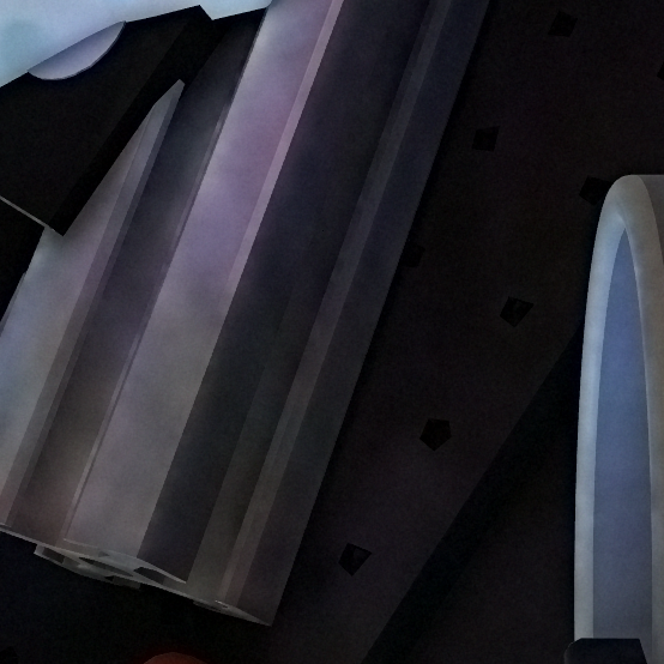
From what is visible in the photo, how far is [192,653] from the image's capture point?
31.6 cm

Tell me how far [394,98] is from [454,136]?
0.017 metres

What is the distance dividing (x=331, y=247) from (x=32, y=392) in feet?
0.193

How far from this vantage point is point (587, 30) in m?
0.328

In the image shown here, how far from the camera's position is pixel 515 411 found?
0.304 metres

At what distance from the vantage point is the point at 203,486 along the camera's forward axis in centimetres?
28.5

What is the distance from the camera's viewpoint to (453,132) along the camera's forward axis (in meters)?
0.334

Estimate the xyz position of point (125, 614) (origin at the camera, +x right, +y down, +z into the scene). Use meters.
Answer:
(-0.037, 0.050, 0.326)

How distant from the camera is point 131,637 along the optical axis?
0.323 m

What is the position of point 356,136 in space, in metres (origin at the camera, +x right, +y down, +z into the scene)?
(0.004, -0.035, 0.325)

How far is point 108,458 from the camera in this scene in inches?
11.19

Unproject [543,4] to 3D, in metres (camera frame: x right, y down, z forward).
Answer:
(0.039, -0.060, 0.336)

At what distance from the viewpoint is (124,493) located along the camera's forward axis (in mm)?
280

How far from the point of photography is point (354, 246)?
0.313m

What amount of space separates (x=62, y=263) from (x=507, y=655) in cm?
9.9
